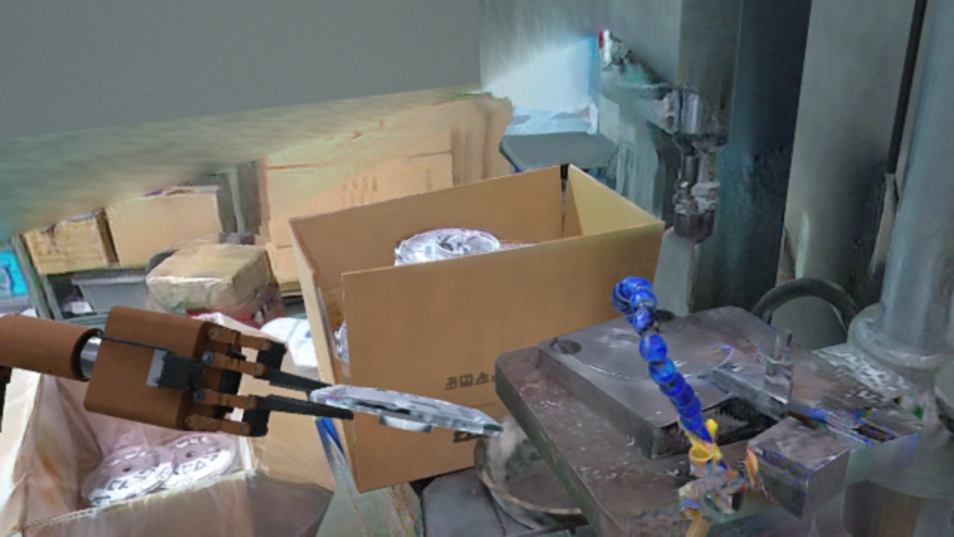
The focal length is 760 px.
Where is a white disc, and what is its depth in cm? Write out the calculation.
Pixel: (422, 413)
Edge pixels: (311, 392), (503, 431)
Size in the image = √((503 - 311)² + (431 - 392)²) = 196 px
Real size ≈ 13.4 cm
Depth = focal length · real size / size in the image = 760 · 13.4 / 196 = 52.0 cm
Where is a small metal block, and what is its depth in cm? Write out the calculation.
Pixel: (787, 451)
Edge pixels: (748, 440), (840, 492)
Size in the image = √((840 - 748)² + (492 - 440)²) = 106 px
Real size ≈ 6.7 cm
Depth = focal length · real size / size in the image = 760 · 6.7 / 106 = 48.0 cm
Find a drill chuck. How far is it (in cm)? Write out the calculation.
Pixel: (699, 227)
Edge pixels: (673, 228), (714, 228)
Size in the image = 714 - 673 = 41 px
Real size ≈ 2.8 cm
Depth = focal length · real size / size in the image = 760 · 2.8 / 41 = 51.9 cm
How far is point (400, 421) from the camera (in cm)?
53.0
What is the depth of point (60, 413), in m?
1.157
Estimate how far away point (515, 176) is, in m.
1.197
